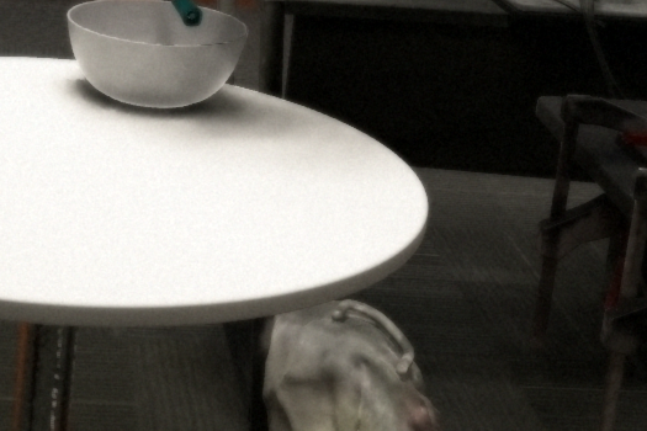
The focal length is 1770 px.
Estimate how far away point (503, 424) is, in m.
2.711
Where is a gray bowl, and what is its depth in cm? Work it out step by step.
Location: (146, 41)
Endpoints: (71, 46), (237, 60)
Size in the image = sqrt((237 - 71)^2 + (60 - 46)^2) = 167 px
Real size ≈ 15.3 cm
Depth = focal length * real size / size in the image = 1770 * 15.3 / 167 = 162.2 cm
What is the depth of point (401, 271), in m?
3.285
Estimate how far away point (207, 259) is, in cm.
127.8
